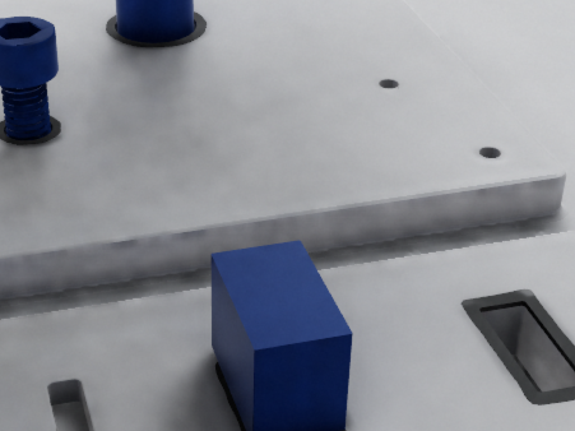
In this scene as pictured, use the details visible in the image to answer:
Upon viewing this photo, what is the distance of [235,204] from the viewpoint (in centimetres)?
20.4

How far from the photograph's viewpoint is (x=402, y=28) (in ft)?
0.863

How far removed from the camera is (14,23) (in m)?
0.216

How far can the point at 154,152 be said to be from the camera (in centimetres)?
21.8

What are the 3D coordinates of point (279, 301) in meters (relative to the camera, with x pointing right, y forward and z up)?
(-0.001, 0.155, -0.011)

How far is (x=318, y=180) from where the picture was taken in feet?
0.693

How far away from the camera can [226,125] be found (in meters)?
0.226

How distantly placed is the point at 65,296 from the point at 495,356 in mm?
68

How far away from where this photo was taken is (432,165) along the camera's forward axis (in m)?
0.216

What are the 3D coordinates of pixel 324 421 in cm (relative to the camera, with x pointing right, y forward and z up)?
(0.5, 15.6, -2.6)

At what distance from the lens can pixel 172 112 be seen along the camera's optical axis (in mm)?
230

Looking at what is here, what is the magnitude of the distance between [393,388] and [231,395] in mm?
22

